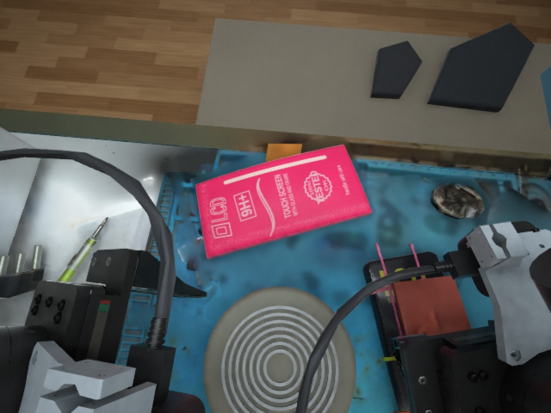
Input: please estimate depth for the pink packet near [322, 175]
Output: 31.6 centimeters
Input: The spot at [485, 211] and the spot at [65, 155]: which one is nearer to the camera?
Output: the spot at [65, 155]
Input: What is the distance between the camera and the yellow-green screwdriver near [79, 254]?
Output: 30.0 centimeters
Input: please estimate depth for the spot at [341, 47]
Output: 87.7 centimeters
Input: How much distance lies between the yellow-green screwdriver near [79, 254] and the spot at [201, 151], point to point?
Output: 16.8 centimeters
